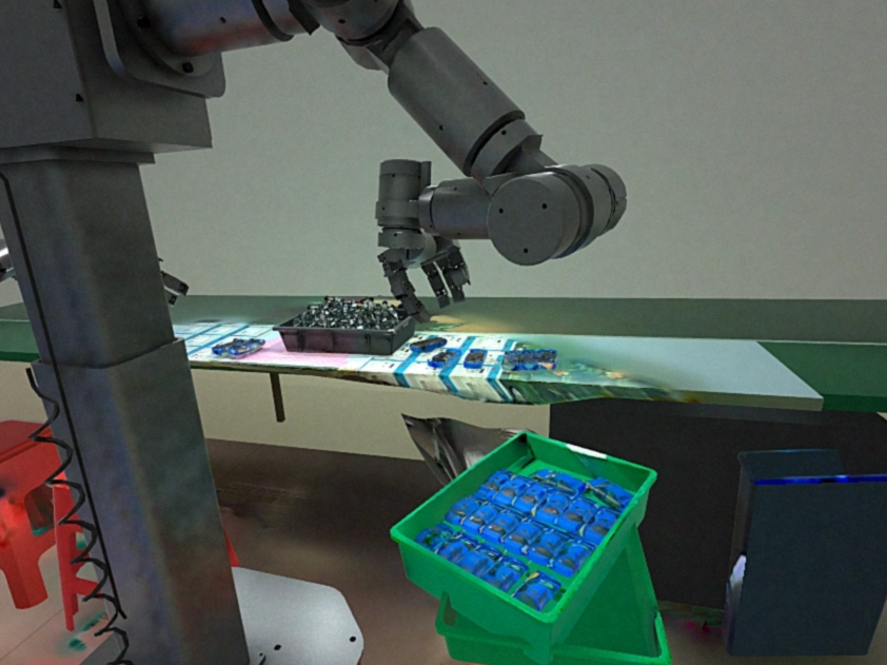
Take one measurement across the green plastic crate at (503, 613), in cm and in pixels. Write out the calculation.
True span ≈ 37.3 cm
Edge pixels: (456, 477), (607, 574)
Span in the image = √((607 − 456)² + (574 − 477)²) = 179 px
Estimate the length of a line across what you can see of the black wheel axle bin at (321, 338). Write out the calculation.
True span ≈ 46.9 cm
Edge pixels: (281, 338), (415, 331)
Span in the image = √((415 − 281)² + (338 − 331)²) = 134 px
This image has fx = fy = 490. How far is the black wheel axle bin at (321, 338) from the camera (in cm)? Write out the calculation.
Depth = focal length × true span / span in the image = 490 × 46.9 / 134 = 171.5 cm
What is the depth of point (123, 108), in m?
0.51
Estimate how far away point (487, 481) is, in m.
1.24
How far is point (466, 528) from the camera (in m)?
1.09
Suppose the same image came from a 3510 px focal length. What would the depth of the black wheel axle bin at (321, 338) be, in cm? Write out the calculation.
Depth = focal length × true span / span in the image = 3510 × 46.9 / 134 = 1228.5 cm
